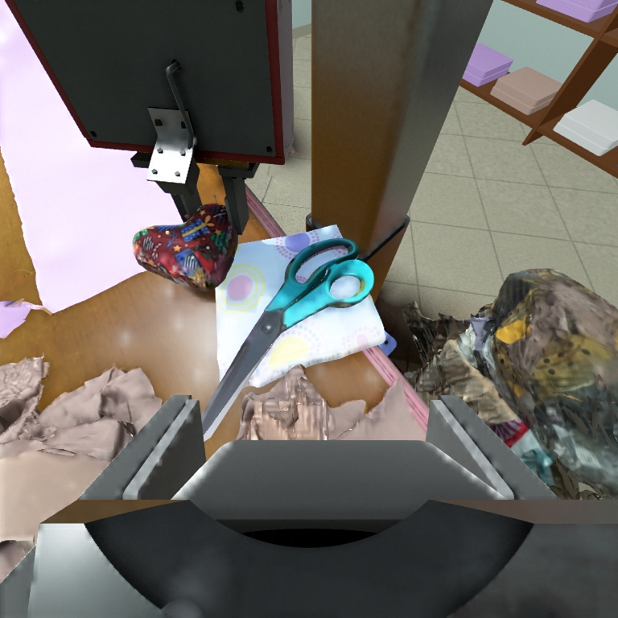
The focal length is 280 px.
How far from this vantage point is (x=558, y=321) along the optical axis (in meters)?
0.572

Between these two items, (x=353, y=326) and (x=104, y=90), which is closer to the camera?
(x=104, y=90)

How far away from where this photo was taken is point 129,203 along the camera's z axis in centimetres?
35.3

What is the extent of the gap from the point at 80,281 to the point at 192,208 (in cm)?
15.3

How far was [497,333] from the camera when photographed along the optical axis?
2.265 ft

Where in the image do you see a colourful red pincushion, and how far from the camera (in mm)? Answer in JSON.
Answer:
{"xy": [198, 266], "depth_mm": 236}

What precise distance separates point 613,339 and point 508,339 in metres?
0.168

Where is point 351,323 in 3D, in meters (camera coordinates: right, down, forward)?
(0.039, 0.013, 0.263)

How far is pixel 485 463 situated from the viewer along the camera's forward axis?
69 millimetres

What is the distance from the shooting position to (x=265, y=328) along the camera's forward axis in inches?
9.77

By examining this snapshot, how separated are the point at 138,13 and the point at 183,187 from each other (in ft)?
0.282

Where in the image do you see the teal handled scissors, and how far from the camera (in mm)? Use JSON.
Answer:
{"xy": [299, 302], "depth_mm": 259}

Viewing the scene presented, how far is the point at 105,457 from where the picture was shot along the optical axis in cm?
18.5

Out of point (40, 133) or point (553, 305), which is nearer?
point (40, 133)

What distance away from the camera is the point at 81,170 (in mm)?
380

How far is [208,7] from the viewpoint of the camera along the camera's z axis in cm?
14.4

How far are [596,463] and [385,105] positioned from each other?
0.762 metres

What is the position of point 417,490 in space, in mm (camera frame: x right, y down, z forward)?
(7, 12, 18)

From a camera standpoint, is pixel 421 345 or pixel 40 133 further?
pixel 421 345

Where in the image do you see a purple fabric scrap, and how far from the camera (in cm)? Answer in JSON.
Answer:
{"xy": [11, 317], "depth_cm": 28.3}
